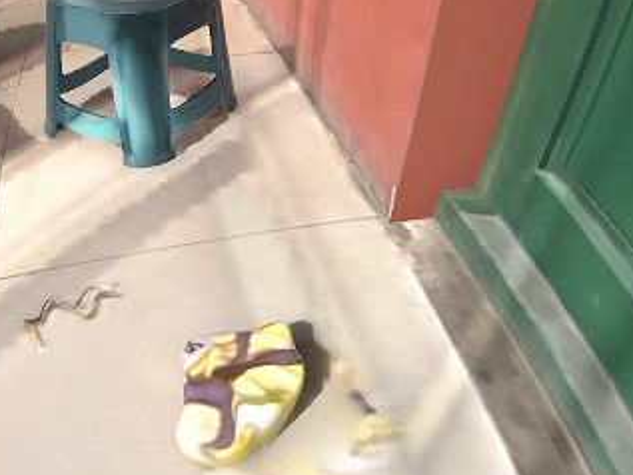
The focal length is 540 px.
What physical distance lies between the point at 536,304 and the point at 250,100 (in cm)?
67.5

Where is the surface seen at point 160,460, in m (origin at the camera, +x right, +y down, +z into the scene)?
(-0.165, 0.233, 0.518)

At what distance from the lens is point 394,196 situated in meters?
0.80

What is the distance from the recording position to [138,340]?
2.049 feet

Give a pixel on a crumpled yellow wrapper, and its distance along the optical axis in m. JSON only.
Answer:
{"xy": [236, 420], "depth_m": 0.512}

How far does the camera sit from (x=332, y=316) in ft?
2.25

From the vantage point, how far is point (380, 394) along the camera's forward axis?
24.04 inches

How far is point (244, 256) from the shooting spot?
29.35 inches

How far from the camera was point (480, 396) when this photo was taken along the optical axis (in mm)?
623

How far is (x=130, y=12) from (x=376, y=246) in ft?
1.65

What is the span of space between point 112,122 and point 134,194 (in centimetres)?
13.3

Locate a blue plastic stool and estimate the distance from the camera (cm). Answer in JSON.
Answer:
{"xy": [104, 18], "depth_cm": 73.4}

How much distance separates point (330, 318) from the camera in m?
0.68

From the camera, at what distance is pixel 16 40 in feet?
4.06

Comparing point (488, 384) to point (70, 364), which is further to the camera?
point (488, 384)

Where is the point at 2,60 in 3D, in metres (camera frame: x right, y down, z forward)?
(-0.770, -0.467, 1.149)

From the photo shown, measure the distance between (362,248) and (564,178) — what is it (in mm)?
303

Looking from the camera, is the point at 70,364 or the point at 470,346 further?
the point at 470,346
